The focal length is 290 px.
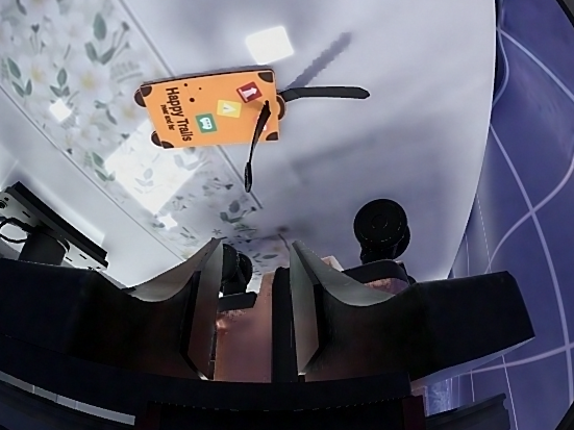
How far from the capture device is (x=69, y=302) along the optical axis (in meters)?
0.03

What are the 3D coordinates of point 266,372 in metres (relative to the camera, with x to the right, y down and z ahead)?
(-0.015, 0.146, 0.247)

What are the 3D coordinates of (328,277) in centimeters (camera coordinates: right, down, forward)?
(1.4, 2.0, 9.3)

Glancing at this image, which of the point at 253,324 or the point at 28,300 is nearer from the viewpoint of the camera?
the point at 28,300

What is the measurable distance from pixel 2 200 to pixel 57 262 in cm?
11.4

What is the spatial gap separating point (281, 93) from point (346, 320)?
0.598 feet

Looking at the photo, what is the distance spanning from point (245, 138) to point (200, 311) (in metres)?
0.17

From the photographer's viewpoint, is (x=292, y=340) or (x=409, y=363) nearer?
(x=409, y=363)

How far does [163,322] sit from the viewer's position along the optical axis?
0.197 feet

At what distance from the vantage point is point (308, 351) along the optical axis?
9.3cm

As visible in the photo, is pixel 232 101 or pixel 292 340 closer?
pixel 232 101

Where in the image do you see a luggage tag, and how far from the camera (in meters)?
(254, 111), 0.213 meters

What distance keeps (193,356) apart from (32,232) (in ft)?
1.20

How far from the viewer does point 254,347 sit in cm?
26.7

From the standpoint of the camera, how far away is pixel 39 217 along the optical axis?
10.94 inches

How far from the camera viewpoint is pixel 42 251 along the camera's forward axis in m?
0.28

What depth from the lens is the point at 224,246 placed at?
1.200 feet

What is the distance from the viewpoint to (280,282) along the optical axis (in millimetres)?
297
